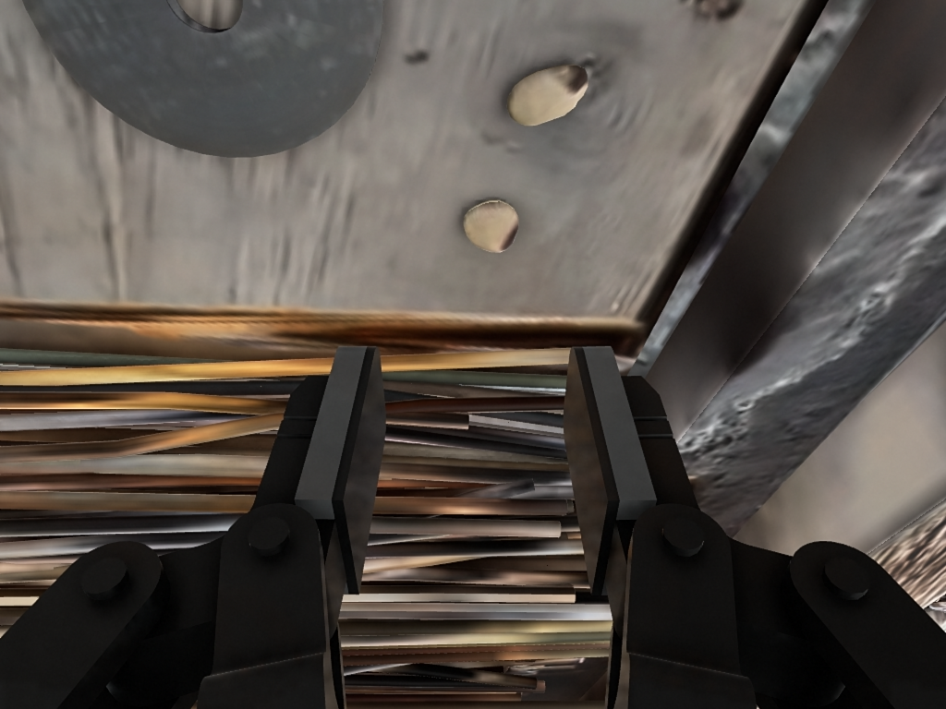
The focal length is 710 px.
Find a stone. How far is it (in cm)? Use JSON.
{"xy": [565, 84], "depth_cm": 20.7}
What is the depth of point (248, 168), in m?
0.23
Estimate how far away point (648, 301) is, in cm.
27.9
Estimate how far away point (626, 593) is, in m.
0.09
